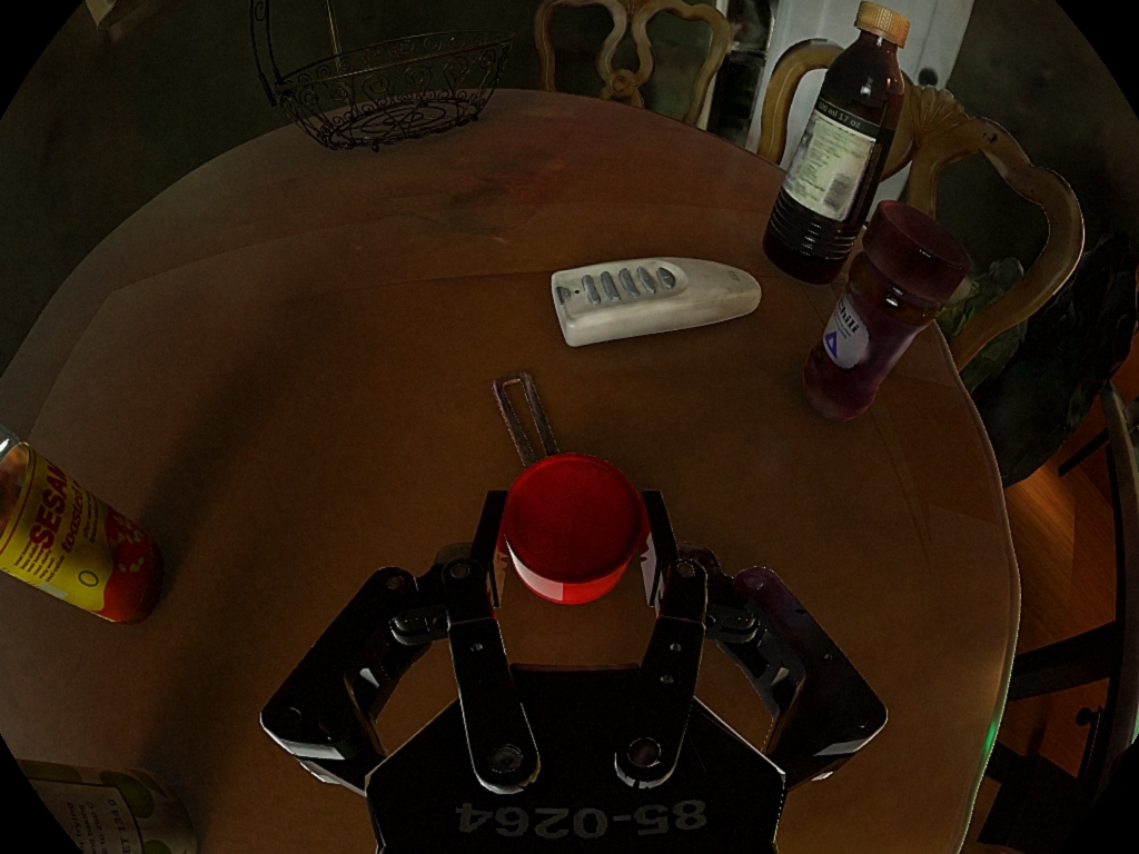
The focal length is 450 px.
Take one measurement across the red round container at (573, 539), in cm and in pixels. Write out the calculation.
Actual size ~ 4.4 cm
Opposite edges: (508, 491), (630, 480)
Size in pixels = sqrt((630 - 508)**2 + (491 - 480)**2) = 122 px
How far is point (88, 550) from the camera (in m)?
0.11
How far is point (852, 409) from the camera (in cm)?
20.5
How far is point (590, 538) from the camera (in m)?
0.15
